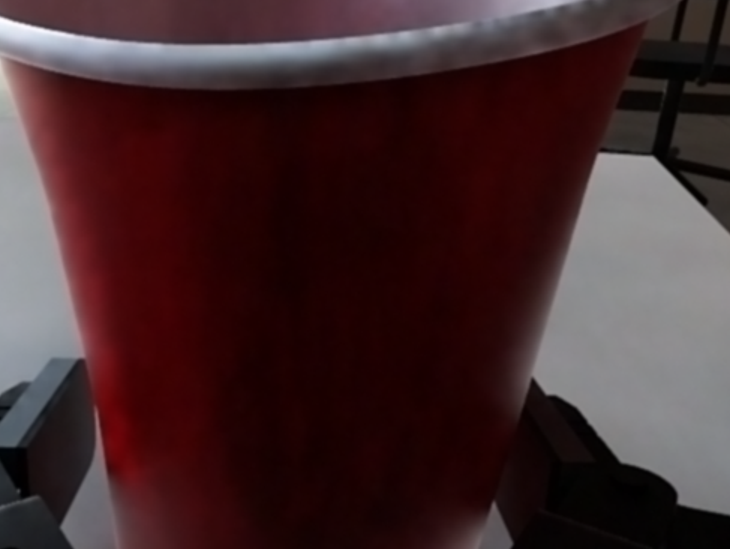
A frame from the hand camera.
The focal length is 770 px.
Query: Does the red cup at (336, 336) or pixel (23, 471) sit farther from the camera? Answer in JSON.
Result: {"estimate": "pixel (23, 471)"}
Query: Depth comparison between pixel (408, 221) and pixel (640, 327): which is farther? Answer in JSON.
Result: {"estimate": "pixel (640, 327)"}
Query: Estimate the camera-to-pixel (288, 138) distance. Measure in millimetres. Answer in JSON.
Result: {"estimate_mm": 69}
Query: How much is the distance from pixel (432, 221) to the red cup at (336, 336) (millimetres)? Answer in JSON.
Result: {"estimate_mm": 16}
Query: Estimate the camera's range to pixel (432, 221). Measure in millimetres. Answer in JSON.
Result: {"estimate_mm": 78}
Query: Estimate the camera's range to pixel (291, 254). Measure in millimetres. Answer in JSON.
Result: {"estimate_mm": 76}
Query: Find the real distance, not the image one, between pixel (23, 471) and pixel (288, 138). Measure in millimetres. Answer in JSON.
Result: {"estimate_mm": 72}
